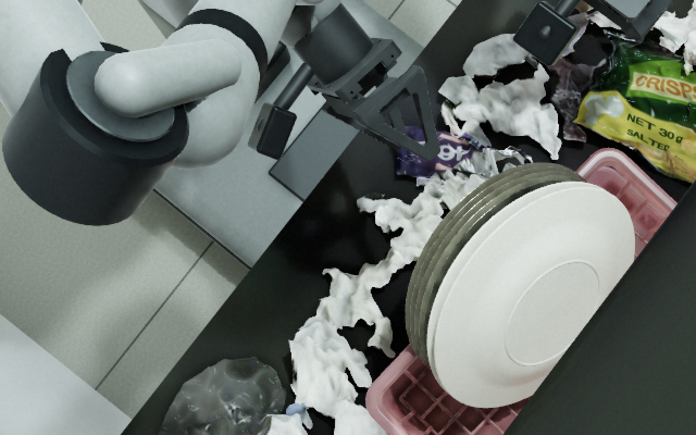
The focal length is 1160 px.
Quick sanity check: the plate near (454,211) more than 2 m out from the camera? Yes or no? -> No
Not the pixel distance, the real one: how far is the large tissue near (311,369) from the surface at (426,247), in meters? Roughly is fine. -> About 0.2 m
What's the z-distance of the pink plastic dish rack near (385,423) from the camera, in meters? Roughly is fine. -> About 1.1 m
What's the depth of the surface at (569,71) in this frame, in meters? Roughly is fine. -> About 1.3 m
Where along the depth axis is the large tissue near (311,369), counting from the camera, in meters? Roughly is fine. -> About 1.2 m
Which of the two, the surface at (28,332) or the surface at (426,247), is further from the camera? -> The surface at (28,332)
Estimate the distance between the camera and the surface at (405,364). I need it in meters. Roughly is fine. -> About 1.1 m
